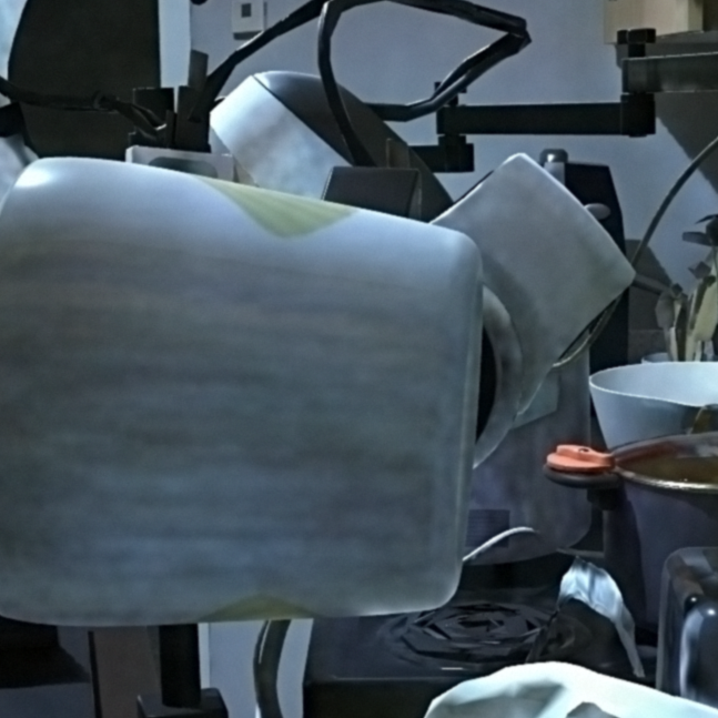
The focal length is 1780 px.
> camera to the spot at pixel (28, 572) longer than camera to the spot at pixel (566, 567)? Answer yes or no.
no
> Find the difference in distance from the camera, the spot at pixel (703, 631) versus the spot at pixel (340, 240).
approx. 33.1 inches
> Where along the depth axis is the white mug at (142, 415), counting from the camera?
approx. 14.0 inches
> What's the depth to the spot at pixel (482, 238)?
approx. 24.8 inches
> Find the depth of the spot at pixel (150, 549).
approx. 14.4 inches
> How far away from the viewer does the spot at pixel (164, 231) sit?
approx. 14.5 inches
